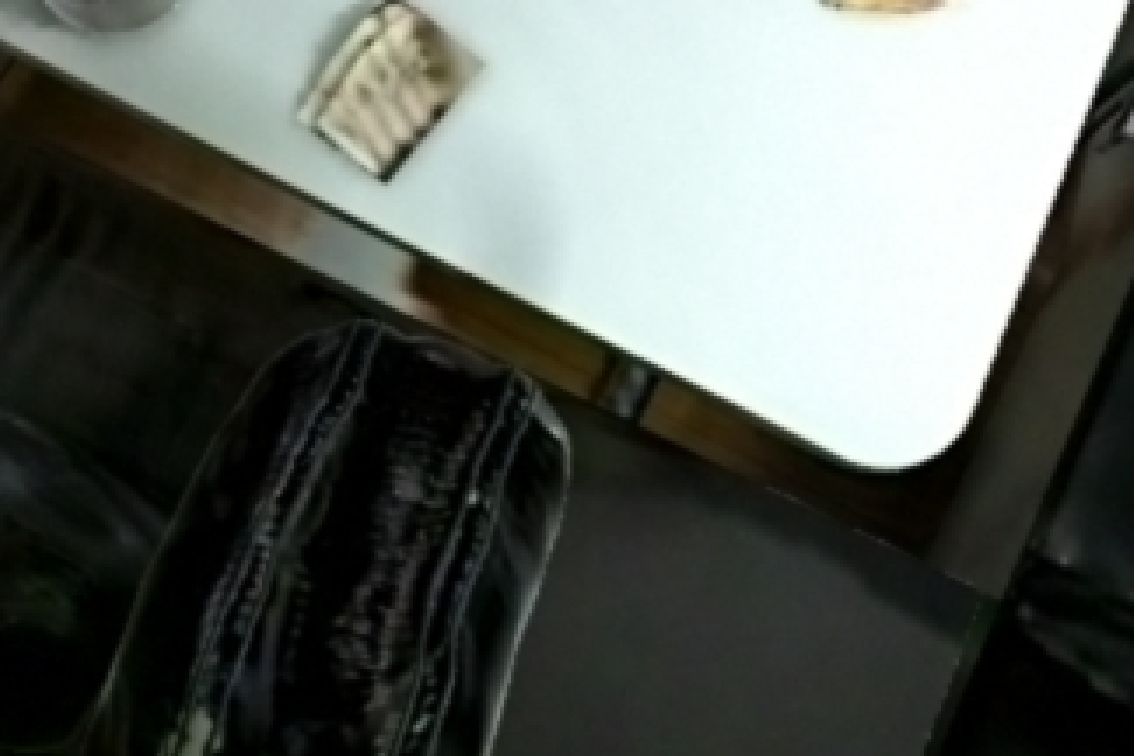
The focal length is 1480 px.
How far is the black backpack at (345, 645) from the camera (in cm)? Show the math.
True size ≈ 31.2 cm
Opposite edges: (147, 573), (503, 704)
Apparent size = sqrt((503 - 147)^2 + (704 - 573)^2) = 379 px
Depth = focal length * true size / apparent size = 1480 * 31.2 / 379 = 121.8 cm
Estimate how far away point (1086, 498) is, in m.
1.71
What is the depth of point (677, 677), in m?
1.58
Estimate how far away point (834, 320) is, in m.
1.50
